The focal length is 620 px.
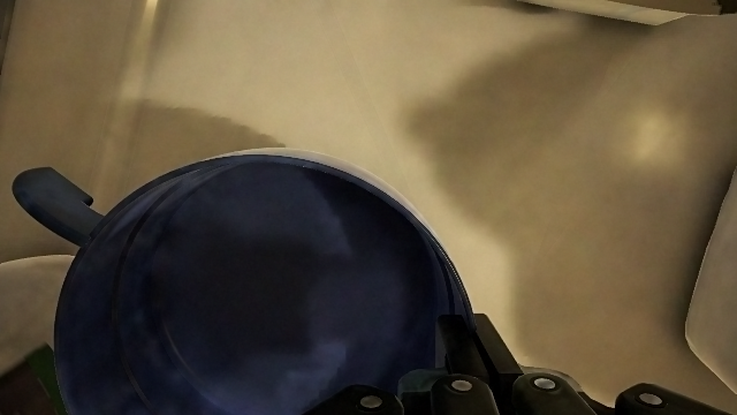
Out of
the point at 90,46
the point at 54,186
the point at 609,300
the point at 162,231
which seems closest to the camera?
the point at 54,186

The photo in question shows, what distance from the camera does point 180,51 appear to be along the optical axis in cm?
24.6

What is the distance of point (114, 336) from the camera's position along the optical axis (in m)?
0.183

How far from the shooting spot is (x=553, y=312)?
0.267m

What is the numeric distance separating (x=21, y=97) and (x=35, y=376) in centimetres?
11.8

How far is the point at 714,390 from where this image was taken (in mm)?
274

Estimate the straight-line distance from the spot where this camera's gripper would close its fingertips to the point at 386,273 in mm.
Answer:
41

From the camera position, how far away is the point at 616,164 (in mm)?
255

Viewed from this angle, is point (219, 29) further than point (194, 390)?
Yes

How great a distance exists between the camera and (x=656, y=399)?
0.116 metres

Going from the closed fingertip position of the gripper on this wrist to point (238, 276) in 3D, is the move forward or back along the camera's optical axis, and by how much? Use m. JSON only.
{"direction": "forward", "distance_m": 0.033}

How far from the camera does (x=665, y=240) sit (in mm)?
261

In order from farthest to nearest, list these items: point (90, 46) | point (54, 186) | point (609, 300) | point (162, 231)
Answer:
point (609, 300), point (90, 46), point (162, 231), point (54, 186)

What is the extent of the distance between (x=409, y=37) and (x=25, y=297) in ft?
0.549

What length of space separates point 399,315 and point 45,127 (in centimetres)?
16.2

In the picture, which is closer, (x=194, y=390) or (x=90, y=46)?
(x=194, y=390)

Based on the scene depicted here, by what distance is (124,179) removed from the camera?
0.839 ft

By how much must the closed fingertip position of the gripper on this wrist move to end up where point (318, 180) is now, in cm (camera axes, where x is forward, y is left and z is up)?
(2.6, 4.1, 4.7)

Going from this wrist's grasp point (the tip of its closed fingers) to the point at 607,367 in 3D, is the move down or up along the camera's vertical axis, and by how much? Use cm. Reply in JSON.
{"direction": "down", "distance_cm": 3.2}

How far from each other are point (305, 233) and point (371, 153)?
6.7 centimetres

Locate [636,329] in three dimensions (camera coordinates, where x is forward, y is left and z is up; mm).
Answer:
(269, -116, -53)

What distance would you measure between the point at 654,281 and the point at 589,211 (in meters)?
0.043

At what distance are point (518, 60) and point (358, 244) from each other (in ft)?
0.350

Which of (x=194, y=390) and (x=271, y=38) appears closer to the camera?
(x=194, y=390)

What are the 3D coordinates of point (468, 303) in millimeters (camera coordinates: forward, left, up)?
(149, -24, -23)

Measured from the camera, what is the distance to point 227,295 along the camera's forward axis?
0.203 meters

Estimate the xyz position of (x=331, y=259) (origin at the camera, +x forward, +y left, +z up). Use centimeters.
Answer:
(19.9, 1.2, -1.7)
